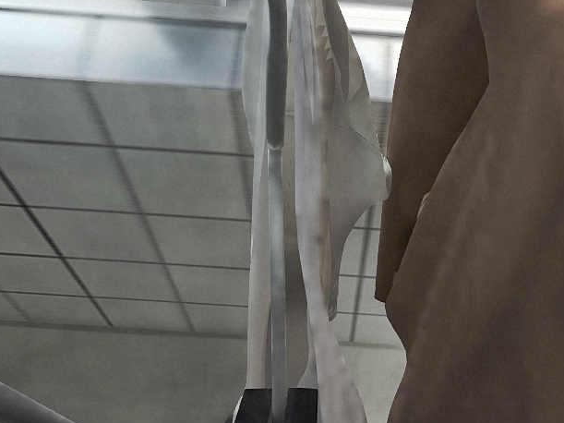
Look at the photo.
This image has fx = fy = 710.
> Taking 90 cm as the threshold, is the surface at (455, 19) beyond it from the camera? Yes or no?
no
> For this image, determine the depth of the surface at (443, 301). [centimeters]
about 42 cm
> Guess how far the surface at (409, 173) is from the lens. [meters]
about 0.60 m
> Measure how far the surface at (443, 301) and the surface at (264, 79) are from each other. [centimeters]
about 21 cm
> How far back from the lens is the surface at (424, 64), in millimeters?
about 502 mm
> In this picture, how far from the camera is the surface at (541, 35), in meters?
about 0.24 m
